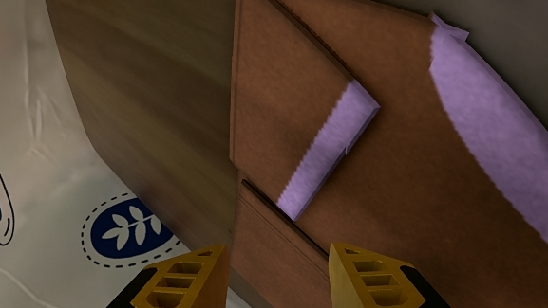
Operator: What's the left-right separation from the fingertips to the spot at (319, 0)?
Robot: Right: 1.5 cm.
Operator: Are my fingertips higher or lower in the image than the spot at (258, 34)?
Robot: Lower.
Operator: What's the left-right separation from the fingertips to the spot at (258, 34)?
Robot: Left: 0.9 cm.
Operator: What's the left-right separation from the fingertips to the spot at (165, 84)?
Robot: Left: 8.4 cm.
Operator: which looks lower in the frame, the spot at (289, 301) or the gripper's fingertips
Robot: The spot at (289, 301).
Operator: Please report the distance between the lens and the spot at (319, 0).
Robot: 11.8 cm.
